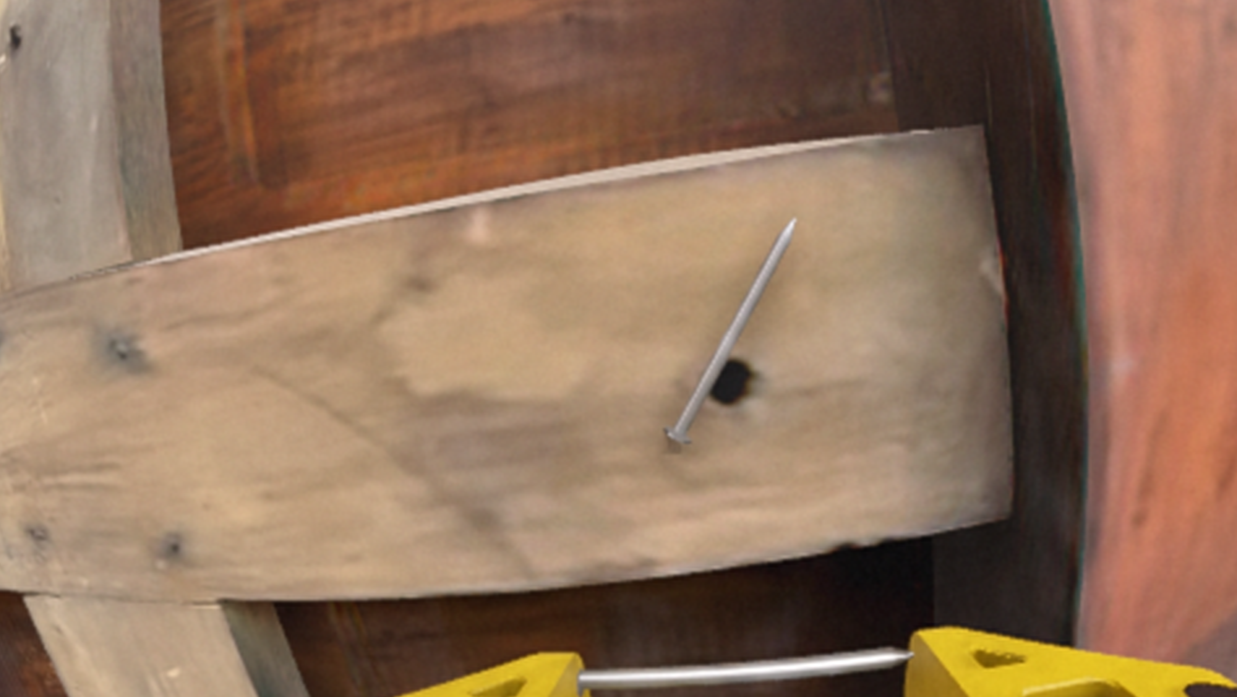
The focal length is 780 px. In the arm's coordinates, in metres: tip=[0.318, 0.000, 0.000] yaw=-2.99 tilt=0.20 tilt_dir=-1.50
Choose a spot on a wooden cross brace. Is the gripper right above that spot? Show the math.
Wooden cross brace: at (337, 437)
Going straight down, the gripper lands at: (733, 519)
Error right in the image ≈ -0.074 m
Error up in the image ≈ 0.019 m
Image right, in the arm's axes = (cos(yaw), sin(yaw)) = (cos(-2.99), sin(-2.99)) = (-0.989, -0.151)
Image up, in the arm's axes = (-sin(yaw), cos(yaw)) = (0.151, -0.989)
Move = error right · image right + error up · image up = -0.074 · (-0.989, -0.151) + 0.019 · (0.151, -0.989) = (0.076, -0.008) m
Goal = tip + move = (0.318, 0.000) + (0.076, -0.008) = (0.394, -0.008) m
Distance to move = √(0.076² + (-0.008)²) = 0.076 m
Lined up (within 0.02 m)? 0.076 ≥ 0.02, so no
